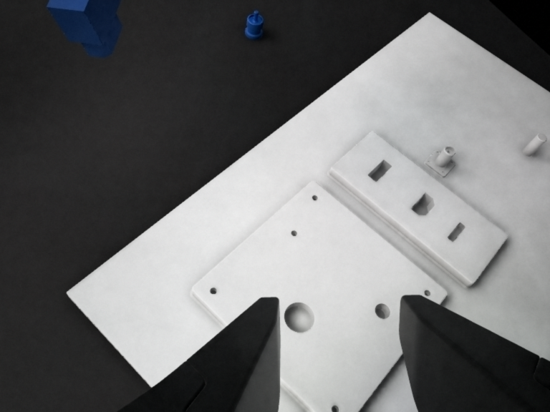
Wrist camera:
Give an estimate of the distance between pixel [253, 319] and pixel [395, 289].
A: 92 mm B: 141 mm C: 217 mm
C
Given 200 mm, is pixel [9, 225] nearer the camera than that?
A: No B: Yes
A
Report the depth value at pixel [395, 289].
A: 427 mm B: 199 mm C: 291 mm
C
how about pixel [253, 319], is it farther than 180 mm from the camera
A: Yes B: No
B
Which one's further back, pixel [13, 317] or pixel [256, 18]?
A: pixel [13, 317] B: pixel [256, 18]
B
